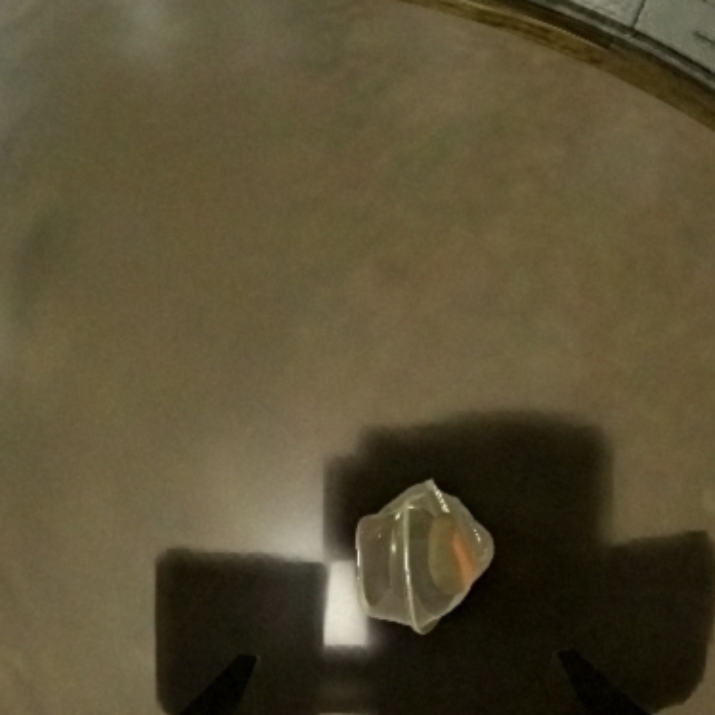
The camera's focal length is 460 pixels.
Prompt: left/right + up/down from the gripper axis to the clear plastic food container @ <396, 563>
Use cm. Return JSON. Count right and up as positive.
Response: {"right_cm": -0.2, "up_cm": 0.9}

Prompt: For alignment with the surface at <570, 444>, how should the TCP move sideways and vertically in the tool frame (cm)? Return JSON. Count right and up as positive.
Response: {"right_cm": 5.8, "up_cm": 1.8}

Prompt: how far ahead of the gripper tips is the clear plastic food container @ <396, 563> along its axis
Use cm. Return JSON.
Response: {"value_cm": 2.8}

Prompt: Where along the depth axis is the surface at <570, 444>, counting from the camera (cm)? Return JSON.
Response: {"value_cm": 14.8}

